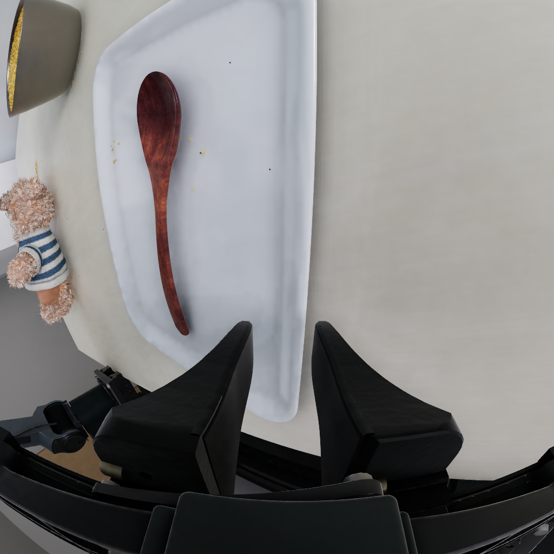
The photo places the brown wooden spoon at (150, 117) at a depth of 0.14 m.
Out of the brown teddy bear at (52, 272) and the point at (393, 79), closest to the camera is the point at (393, 79).
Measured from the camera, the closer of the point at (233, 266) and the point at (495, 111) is the point at (495, 111).
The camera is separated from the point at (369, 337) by 0.13 m.
